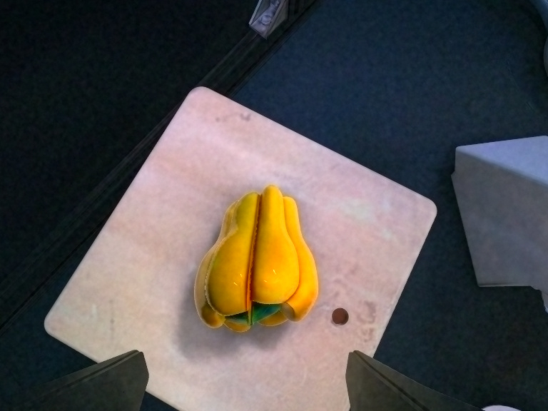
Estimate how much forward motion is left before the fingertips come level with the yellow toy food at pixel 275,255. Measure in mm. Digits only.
47
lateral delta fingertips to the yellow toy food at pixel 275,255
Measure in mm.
right 8
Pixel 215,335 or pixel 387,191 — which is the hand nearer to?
pixel 215,335
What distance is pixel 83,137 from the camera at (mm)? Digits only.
255
